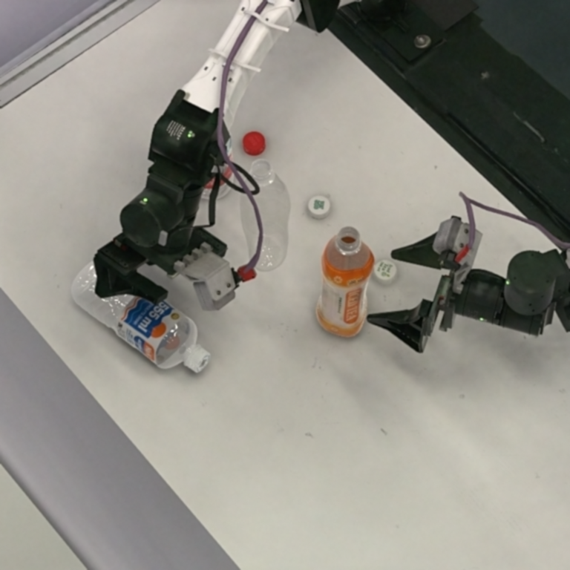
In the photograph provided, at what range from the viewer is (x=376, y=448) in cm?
226.7

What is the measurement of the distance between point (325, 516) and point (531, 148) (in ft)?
1.95

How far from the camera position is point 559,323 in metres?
2.34

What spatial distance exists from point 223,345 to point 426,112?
0.45m

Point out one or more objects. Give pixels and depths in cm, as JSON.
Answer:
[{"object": "orange bottle", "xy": [340, 281], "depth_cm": 219.9}, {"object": "red bottle cap", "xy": [252, 148], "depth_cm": 246.1}]

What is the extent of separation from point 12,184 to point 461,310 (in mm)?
674

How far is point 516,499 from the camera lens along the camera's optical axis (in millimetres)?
2229

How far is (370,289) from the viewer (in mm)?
2372

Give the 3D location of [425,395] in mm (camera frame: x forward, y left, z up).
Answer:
(2298, -178, -141)

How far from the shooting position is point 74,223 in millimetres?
2433

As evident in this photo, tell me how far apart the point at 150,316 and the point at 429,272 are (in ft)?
1.23

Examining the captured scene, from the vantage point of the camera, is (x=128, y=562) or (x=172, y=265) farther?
(x=172, y=265)

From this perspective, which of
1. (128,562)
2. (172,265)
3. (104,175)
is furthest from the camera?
(104,175)

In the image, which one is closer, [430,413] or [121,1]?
[430,413]

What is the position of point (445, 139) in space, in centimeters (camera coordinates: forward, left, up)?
(247.4, -21.9, 19.8)

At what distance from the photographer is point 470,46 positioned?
99.79 inches

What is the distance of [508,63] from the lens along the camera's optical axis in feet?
8.27

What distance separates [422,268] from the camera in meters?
2.38
